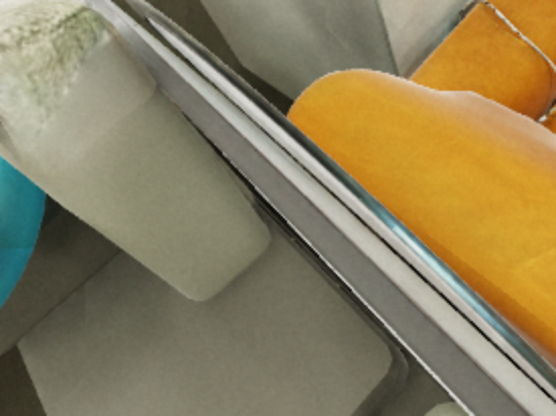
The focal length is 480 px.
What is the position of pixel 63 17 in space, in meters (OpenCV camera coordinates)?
(-0.178, -0.170, 0.447)

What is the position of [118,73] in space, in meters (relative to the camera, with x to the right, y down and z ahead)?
(-0.146, -0.135, 0.495)

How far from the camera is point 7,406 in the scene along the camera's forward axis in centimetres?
152.4

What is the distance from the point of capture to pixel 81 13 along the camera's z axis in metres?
0.455

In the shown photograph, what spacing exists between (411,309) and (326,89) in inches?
9.17

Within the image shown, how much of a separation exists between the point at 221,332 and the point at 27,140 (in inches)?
16.96

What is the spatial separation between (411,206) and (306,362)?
1.379 ft

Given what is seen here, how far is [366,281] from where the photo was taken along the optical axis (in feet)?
1.166

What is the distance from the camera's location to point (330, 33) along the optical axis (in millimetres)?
976

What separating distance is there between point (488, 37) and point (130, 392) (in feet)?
2.677

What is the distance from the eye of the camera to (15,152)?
516mm

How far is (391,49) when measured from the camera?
32.37 inches

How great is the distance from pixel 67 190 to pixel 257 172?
0.740 ft

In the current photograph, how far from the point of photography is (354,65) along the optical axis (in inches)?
39.69

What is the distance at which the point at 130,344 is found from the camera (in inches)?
34.35

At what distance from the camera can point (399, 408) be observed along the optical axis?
30.48 inches

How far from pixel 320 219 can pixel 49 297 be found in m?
0.686

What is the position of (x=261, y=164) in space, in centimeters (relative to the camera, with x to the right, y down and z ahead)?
(-0.9, -4.2, 44.0)
